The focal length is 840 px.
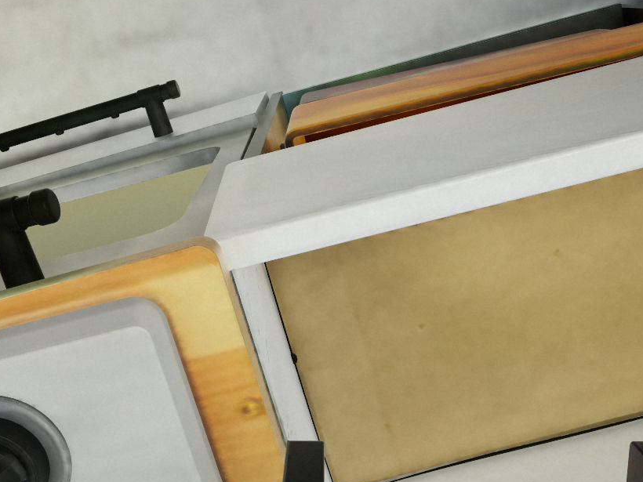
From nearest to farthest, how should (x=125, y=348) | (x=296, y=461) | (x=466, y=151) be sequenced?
(x=296, y=461), (x=125, y=348), (x=466, y=151)

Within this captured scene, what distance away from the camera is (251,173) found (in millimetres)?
388

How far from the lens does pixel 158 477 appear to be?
28.6 cm

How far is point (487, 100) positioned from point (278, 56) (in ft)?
1.447

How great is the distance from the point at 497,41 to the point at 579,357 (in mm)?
469

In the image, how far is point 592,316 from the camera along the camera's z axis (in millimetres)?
378

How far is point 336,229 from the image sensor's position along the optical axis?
11.39 inches

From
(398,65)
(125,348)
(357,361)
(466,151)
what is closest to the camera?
(125,348)

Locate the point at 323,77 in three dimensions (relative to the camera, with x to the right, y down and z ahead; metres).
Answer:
(0.002, -0.160, 0.825)

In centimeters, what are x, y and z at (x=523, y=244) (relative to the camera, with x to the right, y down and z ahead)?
(8.7, 0.1, 36.3)

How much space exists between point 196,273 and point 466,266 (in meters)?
0.135

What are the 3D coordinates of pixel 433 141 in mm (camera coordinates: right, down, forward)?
(47, -42, 353)

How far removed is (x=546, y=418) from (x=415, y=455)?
0.066m

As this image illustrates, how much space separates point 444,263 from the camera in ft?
1.197

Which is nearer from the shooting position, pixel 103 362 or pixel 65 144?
pixel 103 362

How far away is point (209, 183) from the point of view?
1.545 ft

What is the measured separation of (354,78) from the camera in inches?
31.34

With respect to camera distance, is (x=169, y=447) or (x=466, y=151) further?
(x=466, y=151)

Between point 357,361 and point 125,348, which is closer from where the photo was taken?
point 125,348

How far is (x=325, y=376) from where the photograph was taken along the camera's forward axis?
15.20 inches

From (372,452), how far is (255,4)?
52.5cm

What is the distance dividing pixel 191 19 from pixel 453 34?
0.253m

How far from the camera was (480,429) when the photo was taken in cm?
40.6
